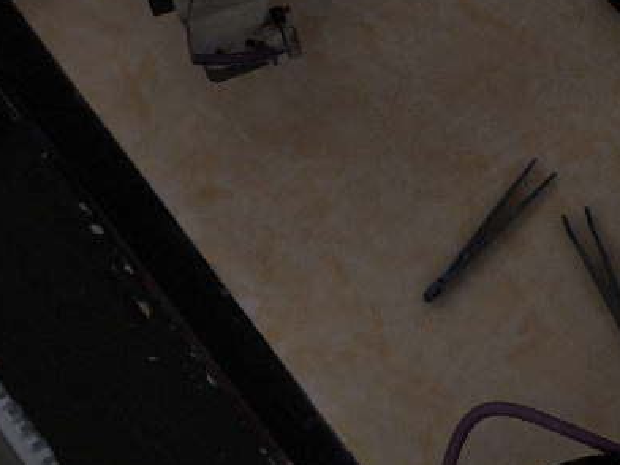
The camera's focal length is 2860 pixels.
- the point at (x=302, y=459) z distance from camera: 180 centimeters
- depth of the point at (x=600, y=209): 185 centimeters
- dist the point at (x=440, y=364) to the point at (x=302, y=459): 11 centimeters
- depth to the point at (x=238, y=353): 182 centimeters
